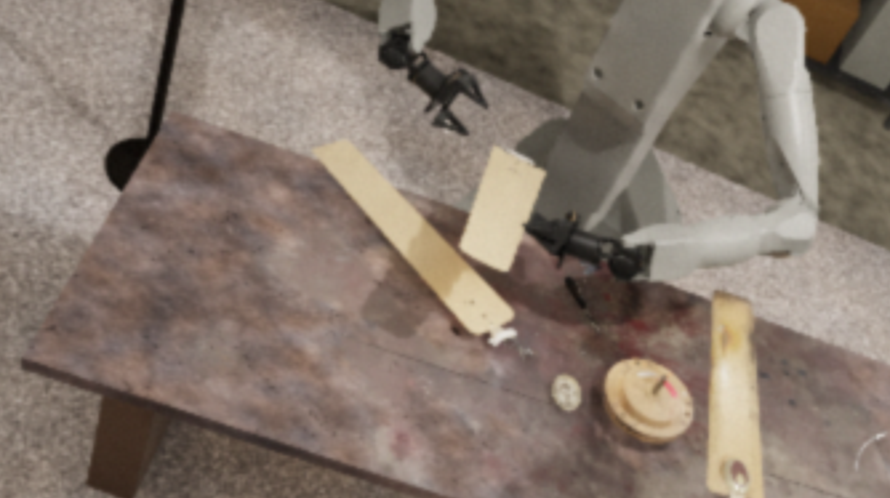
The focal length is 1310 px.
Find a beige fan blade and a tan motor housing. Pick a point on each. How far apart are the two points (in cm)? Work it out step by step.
Beige fan blade: at (510, 182), depth ≈ 278.0 cm
Tan motor housing: at (638, 403), depth ≈ 263.7 cm
Offset across the image ≈ 53.6 cm
Depth offset = 278.0 − 263.7 = 14.3 cm
Distance = √(offset across the image² + depth offset²) = √(53.6² + 14.3²) = 55.5 cm
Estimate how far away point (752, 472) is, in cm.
273.5
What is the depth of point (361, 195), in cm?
279.8
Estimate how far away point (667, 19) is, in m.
2.811
